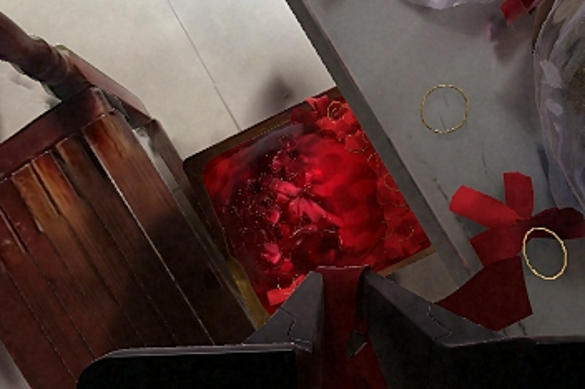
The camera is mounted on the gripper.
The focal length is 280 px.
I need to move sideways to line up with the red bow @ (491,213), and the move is 10.0 centimetres right.
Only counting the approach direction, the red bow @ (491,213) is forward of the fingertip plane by 6.3 centimetres.
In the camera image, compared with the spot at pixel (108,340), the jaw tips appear higher.
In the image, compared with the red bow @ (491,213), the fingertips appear lower.
